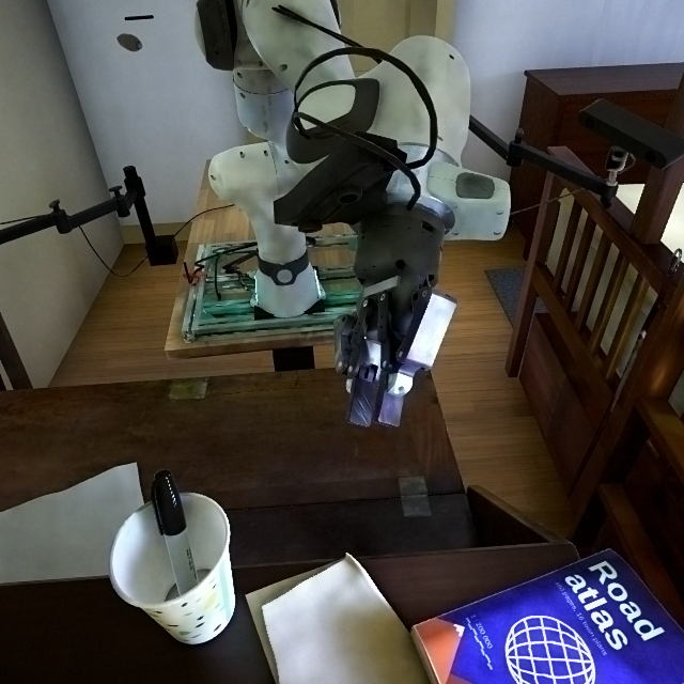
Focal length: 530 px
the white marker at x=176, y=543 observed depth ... 418 millimeters
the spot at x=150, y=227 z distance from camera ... 1565 millimeters
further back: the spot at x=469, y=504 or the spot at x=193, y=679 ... the spot at x=469, y=504
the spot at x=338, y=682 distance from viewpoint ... 412 millimeters
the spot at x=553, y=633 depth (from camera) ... 408 millimeters
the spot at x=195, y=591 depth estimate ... 365 millimeters
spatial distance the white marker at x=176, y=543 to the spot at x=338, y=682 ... 166 millimeters
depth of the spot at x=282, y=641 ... 434 millimeters
